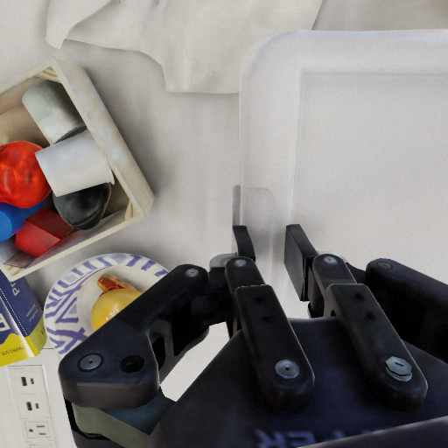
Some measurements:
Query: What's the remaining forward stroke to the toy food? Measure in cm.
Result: Around 15.0 cm forward.
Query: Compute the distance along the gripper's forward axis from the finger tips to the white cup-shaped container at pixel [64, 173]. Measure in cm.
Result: That'd be 10.1 cm.
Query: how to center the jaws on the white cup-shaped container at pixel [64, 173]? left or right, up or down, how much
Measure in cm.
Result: Move 13.5 cm to the left and 1.2 cm up to align with the white cup-shaped container at pixel [64, 173].
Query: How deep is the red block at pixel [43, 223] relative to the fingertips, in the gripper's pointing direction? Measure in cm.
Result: Approximately 13.6 cm.
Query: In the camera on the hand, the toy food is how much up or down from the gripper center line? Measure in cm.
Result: Jog 11.5 cm down.
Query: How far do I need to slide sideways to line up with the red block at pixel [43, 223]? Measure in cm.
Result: It's 17.6 cm to the left.
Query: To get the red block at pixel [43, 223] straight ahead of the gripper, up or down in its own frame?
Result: In the gripper's frame, the vertical direction toward the red block at pixel [43, 223] is down.
